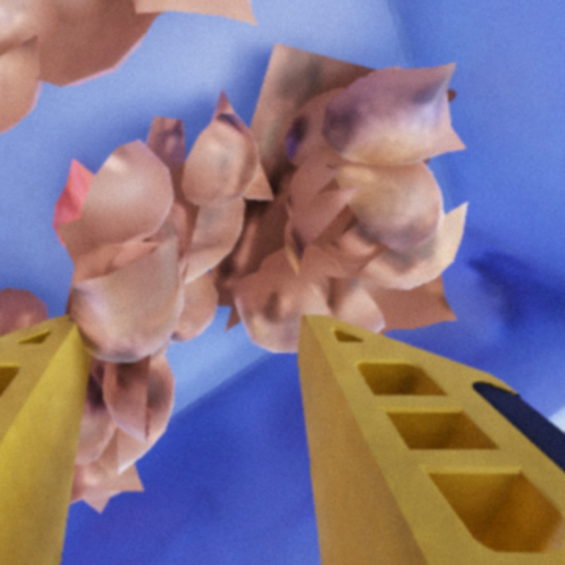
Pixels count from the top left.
[request] Is the point at [56, 461] further back in the scene than the point at [206, 304]?
[reply] no
[request] Is the point at [382, 561] further back in the scene than the point at [424, 76]?
[reply] no
[request] Is the point at [59, 361] further back in the scene than the point at [146, 114]?
[reply] no
[request] The point at [382, 561] to the point at [146, 114], how far? Reply in plain English.
[reply] About 11.1 centimeters apart.
